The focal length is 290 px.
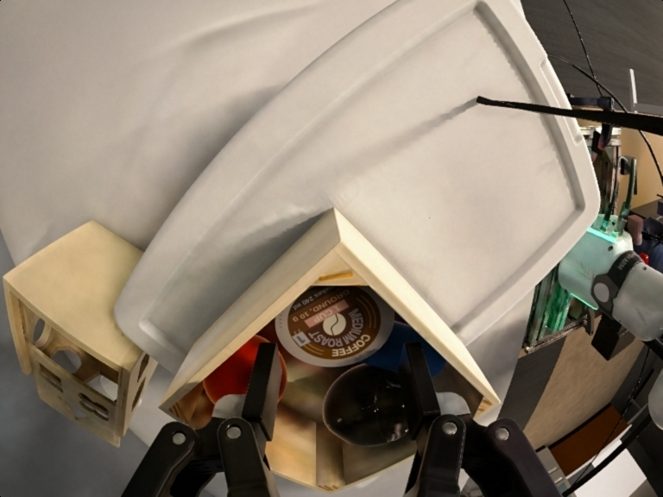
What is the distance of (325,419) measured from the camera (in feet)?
0.470

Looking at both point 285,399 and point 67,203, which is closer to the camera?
point 285,399

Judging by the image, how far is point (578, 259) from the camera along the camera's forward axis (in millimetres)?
375

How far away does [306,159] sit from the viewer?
0.438ft

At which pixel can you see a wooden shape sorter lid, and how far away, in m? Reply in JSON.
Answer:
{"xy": [64, 394], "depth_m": 0.181}

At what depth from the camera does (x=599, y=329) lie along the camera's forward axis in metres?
0.596

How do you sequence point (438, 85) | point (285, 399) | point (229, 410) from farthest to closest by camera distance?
point (285, 399) > point (438, 85) > point (229, 410)

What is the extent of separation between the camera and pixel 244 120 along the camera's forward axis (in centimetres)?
22.8

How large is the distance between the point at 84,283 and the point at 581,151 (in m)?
0.392

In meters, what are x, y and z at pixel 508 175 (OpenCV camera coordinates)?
(0.105, -0.043, 0.143)

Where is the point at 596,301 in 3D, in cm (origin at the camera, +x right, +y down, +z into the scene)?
(45.9, 9.2, 33.5)

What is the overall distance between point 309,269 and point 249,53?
0.221 meters

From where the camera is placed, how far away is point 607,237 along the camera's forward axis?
0.329 m

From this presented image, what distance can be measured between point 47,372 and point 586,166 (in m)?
0.517

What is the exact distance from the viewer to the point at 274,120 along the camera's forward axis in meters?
0.119

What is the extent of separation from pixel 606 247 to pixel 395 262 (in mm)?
465

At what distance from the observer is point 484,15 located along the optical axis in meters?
0.102

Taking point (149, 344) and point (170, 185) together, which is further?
point (170, 185)
